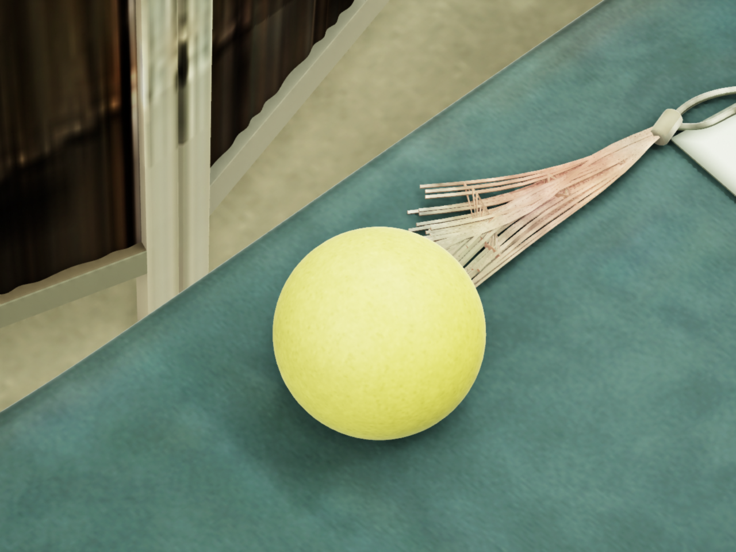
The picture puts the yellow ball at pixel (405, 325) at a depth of 57.4 cm.
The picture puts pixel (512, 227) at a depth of 65.3 cm.
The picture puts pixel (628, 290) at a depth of 64.6 cm.
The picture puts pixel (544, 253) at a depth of 65.2 cm.
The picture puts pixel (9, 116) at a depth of 129.9 cm.
